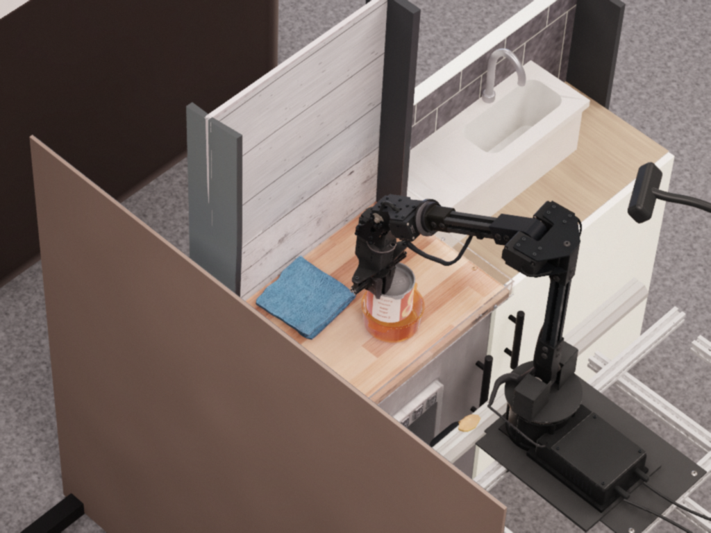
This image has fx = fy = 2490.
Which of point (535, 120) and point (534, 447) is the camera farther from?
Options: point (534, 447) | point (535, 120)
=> point (535, 120)
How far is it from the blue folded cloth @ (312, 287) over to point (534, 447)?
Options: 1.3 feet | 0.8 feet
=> 1.3 feet
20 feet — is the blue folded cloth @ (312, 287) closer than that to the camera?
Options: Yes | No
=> Yes
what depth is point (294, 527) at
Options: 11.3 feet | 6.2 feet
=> 11.3 feet
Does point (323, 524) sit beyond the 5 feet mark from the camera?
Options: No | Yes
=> Yes
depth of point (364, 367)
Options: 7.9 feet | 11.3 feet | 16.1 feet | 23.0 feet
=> 11.3 feet
